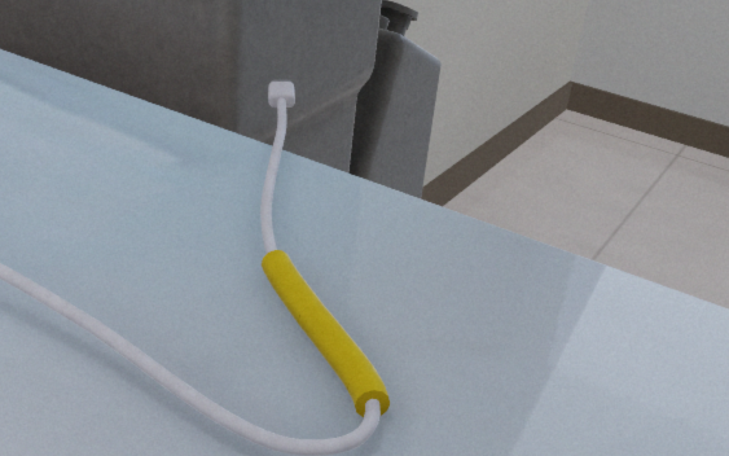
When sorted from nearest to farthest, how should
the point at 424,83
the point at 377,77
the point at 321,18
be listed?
the point at 321,18
the point at 377,77
the point at 424,83

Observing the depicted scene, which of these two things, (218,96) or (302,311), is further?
(218,96)

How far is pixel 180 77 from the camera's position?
1.434ft

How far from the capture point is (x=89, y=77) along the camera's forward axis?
46.4 cm

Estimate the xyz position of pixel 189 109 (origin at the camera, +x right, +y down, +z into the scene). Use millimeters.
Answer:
(-82, -55, 442)

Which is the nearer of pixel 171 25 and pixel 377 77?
pixel 171 25

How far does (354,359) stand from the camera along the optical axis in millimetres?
220

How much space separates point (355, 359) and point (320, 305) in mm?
25

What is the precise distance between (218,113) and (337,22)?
0.100 meters

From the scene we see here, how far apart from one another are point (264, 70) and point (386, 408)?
0.268m

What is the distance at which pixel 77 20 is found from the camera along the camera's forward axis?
0.454 m

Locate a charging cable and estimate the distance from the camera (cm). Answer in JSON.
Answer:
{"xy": [320, 318], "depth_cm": 23.5}

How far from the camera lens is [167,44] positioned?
0.433 m

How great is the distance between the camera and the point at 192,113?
17.41 inches

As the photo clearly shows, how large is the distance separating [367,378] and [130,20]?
0.281 meters

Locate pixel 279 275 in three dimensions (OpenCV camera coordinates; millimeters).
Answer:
(-23, 13, 255)

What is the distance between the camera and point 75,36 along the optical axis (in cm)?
45.8

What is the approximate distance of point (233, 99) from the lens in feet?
1.425
